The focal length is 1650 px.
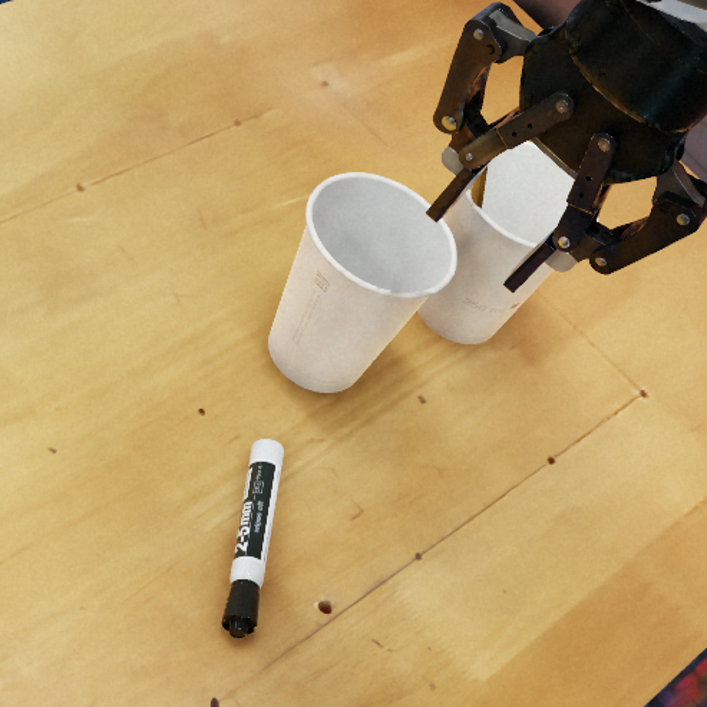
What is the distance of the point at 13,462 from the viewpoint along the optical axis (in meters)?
0.864

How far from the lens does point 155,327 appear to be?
955 mm

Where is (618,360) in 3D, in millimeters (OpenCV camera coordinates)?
(174, 5, 1081)

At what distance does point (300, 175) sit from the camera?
1.078 metres

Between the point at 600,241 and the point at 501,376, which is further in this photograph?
the point at 501,376

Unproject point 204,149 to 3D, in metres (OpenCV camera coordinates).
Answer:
(-0.095, -0.130, 1.060)

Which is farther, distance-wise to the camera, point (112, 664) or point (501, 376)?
point (501, 376)

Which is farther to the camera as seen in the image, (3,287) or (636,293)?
(636,293)

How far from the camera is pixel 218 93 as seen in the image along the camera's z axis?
109.8cm

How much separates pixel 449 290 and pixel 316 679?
0.884 feet

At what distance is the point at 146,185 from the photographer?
102.2cm

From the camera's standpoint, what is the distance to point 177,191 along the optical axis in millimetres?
1029

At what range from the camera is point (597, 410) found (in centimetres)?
104.6

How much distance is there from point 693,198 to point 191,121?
16.92 inches

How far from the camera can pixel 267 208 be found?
41.28 inches

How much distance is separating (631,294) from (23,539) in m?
0.478

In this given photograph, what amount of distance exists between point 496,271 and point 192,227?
7.45 inches

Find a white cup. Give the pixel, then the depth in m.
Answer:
[400,257], 0.961 m
